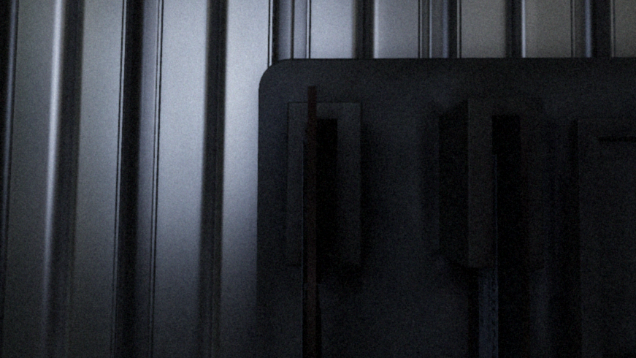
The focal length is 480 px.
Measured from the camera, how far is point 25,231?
12.7 cm

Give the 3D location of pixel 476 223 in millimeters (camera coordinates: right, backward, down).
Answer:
(31, -95, 9)

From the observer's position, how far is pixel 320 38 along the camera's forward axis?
5.04 inches

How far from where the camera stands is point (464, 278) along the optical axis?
4.63 inches

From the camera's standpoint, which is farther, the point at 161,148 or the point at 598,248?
the point at 161,148

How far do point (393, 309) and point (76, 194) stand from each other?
0.291ft

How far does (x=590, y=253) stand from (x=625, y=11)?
0.068 meters

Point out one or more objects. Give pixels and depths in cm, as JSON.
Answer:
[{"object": "ram stick", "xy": [312, 163], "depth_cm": 7.2}]

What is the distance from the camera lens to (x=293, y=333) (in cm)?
11.7

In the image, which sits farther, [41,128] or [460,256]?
[41,128]

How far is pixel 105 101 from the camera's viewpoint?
0.128 meters

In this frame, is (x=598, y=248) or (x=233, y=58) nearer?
(x=598, y=248)

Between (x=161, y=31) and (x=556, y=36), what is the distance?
0.107m

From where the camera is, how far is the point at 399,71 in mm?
119

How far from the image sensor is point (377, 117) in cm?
11.9

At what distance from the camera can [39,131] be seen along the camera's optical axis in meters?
0.128

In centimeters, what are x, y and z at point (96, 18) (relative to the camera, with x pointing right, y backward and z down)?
(-6.1, -12.9, -4.4)
